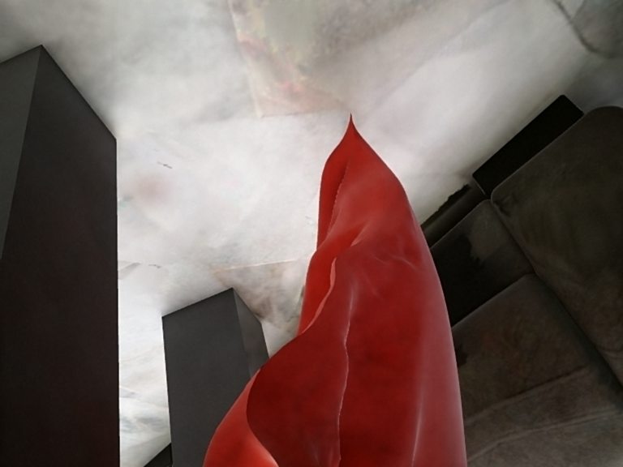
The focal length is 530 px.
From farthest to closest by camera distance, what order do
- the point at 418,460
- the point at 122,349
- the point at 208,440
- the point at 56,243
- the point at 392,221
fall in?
the point at 122,349 → the point at 208,440 → the point at 56,243 → the point at 392,221 → the point at 418,460

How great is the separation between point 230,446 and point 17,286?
0.30 m

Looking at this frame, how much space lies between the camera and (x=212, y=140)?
708 mm

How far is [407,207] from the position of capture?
0.41m

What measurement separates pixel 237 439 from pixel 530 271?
0.71 metres

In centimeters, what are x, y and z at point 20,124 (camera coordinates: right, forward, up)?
(-25.7, 46.6, 9.7)

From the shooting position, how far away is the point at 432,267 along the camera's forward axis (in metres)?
0.40

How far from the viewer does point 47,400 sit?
34.4 centimetres

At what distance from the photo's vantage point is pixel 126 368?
3.394ft

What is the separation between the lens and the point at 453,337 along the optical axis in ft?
2.52

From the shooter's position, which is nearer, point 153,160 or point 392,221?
point 392,221

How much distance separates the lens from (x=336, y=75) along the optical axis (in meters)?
0.69

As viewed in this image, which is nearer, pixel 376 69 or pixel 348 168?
pixel 348 168

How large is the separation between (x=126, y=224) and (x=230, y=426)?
69.9 centimetres

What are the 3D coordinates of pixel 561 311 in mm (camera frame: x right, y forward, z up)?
(325, 683, -102)

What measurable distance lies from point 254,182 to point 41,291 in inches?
16.73

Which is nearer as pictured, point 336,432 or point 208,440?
point 336,432

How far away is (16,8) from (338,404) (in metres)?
0.56

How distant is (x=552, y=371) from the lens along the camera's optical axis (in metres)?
0.65

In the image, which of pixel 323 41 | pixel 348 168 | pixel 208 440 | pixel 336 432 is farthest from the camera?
pixel 208 440

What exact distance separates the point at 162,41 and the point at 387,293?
45.2 cm

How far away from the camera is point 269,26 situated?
615 millimetres

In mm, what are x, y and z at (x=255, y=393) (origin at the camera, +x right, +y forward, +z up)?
(-14, 131, -40)
